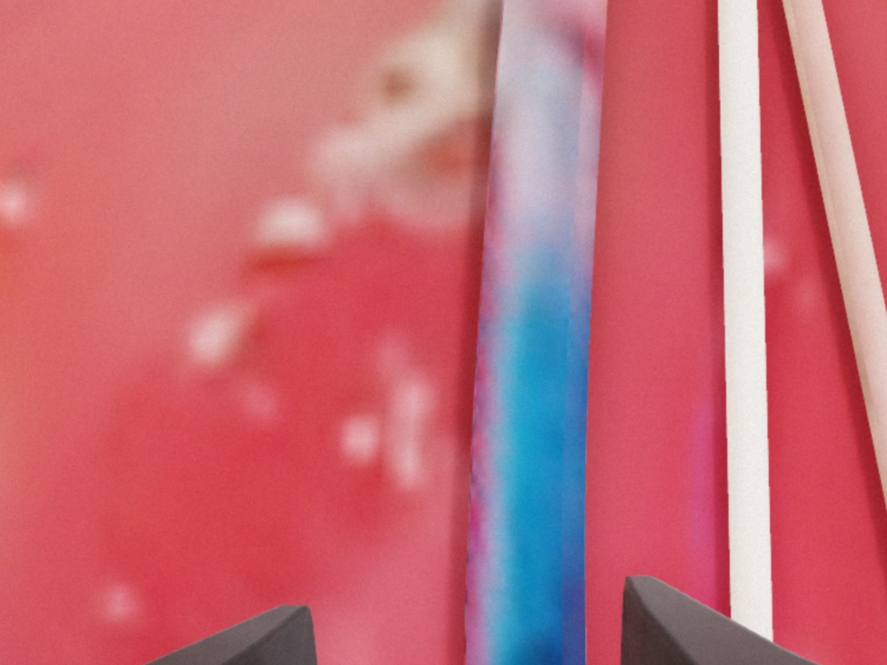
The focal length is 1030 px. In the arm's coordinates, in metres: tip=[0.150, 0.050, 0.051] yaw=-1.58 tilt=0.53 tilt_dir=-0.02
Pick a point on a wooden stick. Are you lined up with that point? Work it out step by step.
Wooden stick: at (805, 8)
Where the gripper would land: (477, 640)
Offset right in the picture ≈ 0.038 m
Offset up in the picture ≈ 0.075 m
Picture right, in the arm's axes = (cos(yaw), sin(yaw)) = (cos(-1.58), sin(-1.58)) = (-0.009, -1.000)
Picture up, in the arm's axes = (-sin(yaw), cos(yaw)) = (1.000, -0.009)
Move = offset right × picture right + offset up × picture up = 0.038 × (-0.009, -1.000) + 0.075 × (1.000, -0.009) = (0.075, -0.039) m
Goal = tip + move = (0.150, 0.050) + (0.075, -0.039) = (0.225, 0.011) m
Length of the move = √(0.075² + (-0.039)²) = 0.085 m
Lined up (within 0.02 m)? 0.085 ≥ 0.02, so no
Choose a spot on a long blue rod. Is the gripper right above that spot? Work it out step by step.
Long blue rod: at (558, 44)
Where the gripper would land: (477, 640)
Offset right in the picture ≈ 0.008 m
Offset up in the picture ≈ 0.068 m
Picture right, in the arm's axes = (cos(yaw), sin(yaw)) = (cos(-1.58), sin(-1.58)) = (-0.009, -1.000)
Picture up, in the arm's axes = (-sin(yaw), cos(yaw)) = (1.000, -0.009)
Move = offset right × picture right + offset up × picture up = 0.008 × (-0.009, -1.000) + 0.068 × (1.000, -0.009) = (0.068, -0.009) m
Goal = tip + move = (0.150, 0.050) + (0.068, -0.009) = (0.218, 0.041) m
Length of the move = √(0.068² + (-0.009)²) = 0.069 m
Lined up (within 0.02 m)? 0.069 ≥ 0.02, so no
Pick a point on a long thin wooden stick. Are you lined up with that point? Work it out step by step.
Long thin wooden stick: at (738, 330)
Where the gripper would land: (477, 640)
Offset right in the picture ≈ 0.030 m
Offset up in the picture ≈ 0.035 m
Picture right, in the arm's axes = (cos(yaw), sin(yaw)) = (cos(-1.58), sin(-1.58)) = (-0.009, -1.000)
Picture up, in the arm's axes = (-sin(yaw), cos(yaw)) = (1.000, -0.009)
Move = offset right × picture right + offset up × picture up = 0.030 × (-0.009, -1.000) + 0.035 × (1.000, -0.009) = (0.035, -0.030) m
Goal = tip + move = (0.150, 0.050) + (0.035, -0.030) = (0.185, 0.020) m
Length of the move = √(0.035² + (-0.030)²) = 0.046 m
Lined up (within 0.02 m)? 0.046 ≥ 0.02, so no
